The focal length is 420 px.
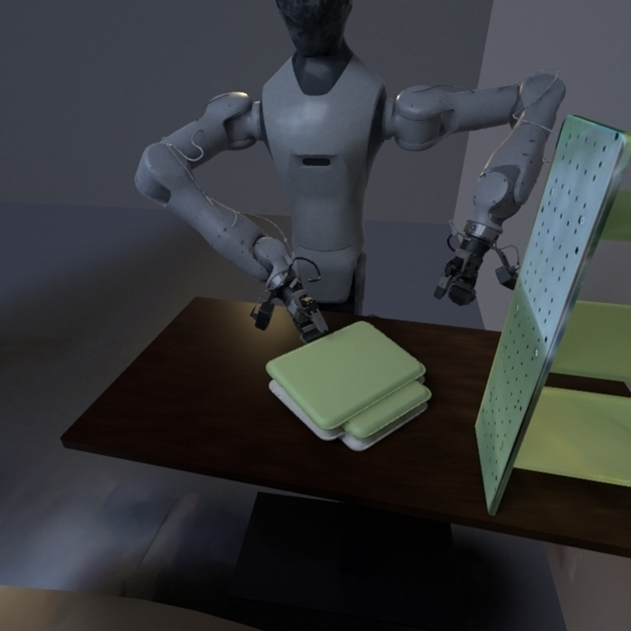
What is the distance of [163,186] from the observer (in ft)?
2.999

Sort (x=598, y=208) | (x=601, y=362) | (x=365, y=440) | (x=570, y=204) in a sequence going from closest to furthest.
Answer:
(x=598, y=208) < (x=570, y=204) < (x=601, y=362) < (x=365, y=440)

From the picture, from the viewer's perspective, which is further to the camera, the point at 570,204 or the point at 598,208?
the point at 570,204

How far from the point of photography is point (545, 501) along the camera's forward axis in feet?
2.314

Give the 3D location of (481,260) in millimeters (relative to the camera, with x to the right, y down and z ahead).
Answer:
(378, -124, 944)

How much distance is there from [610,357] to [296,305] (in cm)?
61.5

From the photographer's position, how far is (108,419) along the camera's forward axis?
2.826 ft

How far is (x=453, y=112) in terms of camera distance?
1001mm

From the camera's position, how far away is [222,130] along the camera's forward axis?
1038mm

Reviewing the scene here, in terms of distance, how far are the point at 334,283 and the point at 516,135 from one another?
0.599 metres

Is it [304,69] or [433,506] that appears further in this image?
[304,69]

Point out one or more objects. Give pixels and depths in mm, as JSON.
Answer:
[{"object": "green tray", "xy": [362, 366], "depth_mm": 903}, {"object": "green rack", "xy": [552, 256], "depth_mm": 535}]

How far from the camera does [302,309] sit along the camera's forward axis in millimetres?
963

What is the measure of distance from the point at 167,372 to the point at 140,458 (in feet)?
0.797

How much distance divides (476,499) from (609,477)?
0.660ft

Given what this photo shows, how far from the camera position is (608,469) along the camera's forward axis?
23.91 inches

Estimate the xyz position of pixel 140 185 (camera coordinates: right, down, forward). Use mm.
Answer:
(-400, -297, 950)

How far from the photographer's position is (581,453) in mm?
631
